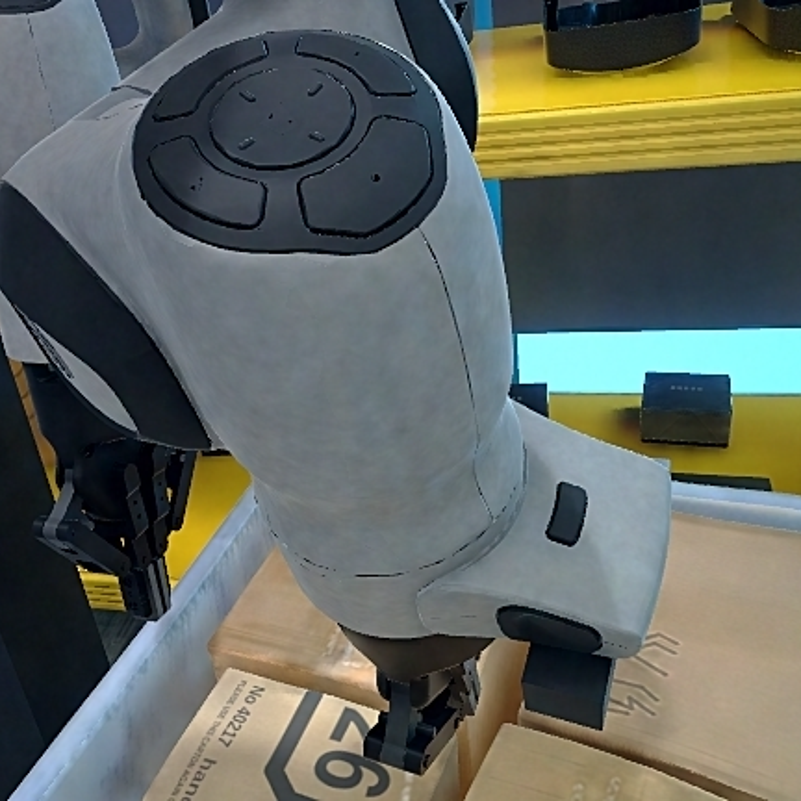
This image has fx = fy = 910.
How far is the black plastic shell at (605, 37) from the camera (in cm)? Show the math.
Physical span ≈ 13.2 cm
Endpoints: (543, 37), (700, 37)
Span in pixels = 700 - 543 = 157 px
Depth = focal length * physical span / span in pixels = 910 * 13.2 / 157 = 76.5 cm
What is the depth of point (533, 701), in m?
0.30
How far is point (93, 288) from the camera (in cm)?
24.6
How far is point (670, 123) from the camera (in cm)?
71.5
